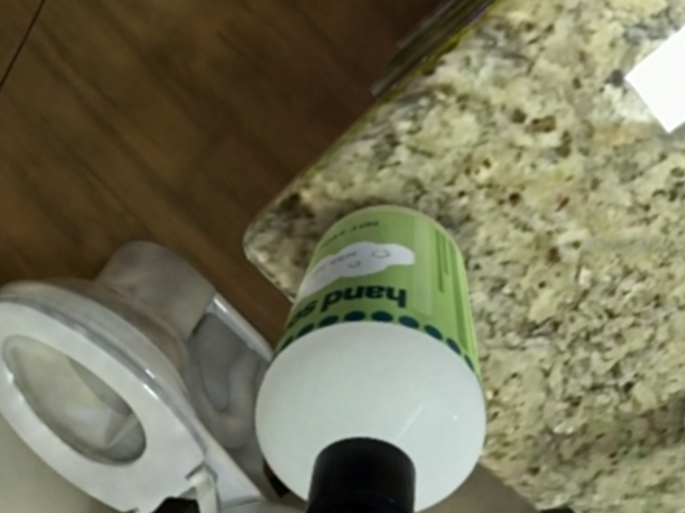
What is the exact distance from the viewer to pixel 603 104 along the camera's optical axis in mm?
223

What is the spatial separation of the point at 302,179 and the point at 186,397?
732 mm

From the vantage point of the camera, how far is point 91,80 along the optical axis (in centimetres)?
109.2

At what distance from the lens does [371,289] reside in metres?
0.174

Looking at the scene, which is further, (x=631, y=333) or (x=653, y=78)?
(x=631, y=333)

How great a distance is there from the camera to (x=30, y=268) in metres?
1.298

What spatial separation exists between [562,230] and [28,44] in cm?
120.9

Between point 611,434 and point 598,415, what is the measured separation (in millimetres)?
18

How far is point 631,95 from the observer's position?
0.721 feet

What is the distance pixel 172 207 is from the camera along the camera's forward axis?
118.5 centimetres

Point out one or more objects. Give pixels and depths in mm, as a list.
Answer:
- green soap pump bottle (408, 319): 161 mm
- toilet seat (131, 492): 951 mm

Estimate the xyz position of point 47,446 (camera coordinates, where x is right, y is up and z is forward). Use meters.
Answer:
(-0.541, -0.348, 0.946)

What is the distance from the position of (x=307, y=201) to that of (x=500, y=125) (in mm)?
90

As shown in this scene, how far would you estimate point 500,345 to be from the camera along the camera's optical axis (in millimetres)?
276

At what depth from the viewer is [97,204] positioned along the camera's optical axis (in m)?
1.204

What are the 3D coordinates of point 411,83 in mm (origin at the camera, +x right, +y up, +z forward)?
(28, 72, 236)
